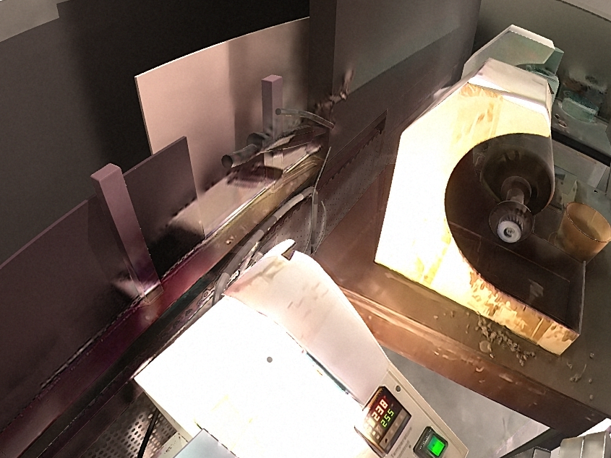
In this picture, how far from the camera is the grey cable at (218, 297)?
32.5 centimeters
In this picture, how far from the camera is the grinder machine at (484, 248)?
65.6 centimeters
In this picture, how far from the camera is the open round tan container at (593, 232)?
64.8 centimeters
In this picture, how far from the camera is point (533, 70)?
113.7 centimeters
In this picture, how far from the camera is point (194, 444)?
11.1 centimeters
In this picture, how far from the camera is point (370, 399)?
32.0 centimeters
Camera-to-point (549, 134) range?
35.3 centimeters
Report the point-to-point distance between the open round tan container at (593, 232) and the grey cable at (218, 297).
77.7 centimeters
